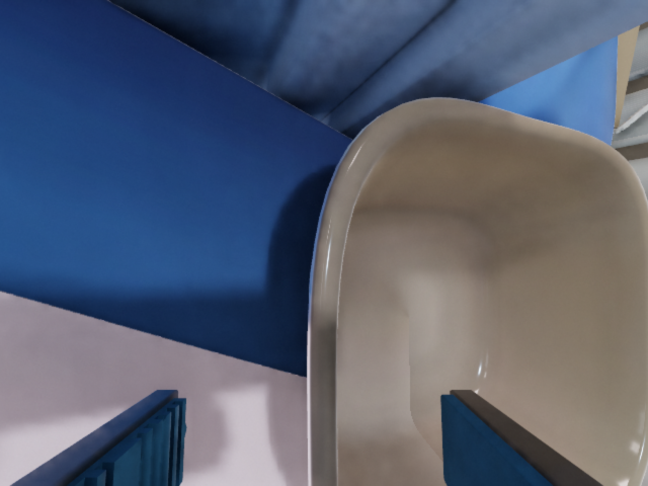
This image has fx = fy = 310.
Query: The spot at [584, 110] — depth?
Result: 29 centimeters.
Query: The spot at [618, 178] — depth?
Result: 17 centimeters.
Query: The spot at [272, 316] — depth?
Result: 17 centimeters.
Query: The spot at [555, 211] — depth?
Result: 19 centimeters.
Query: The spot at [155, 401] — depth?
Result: 7 centimeters.
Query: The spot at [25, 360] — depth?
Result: 12 centimeters.
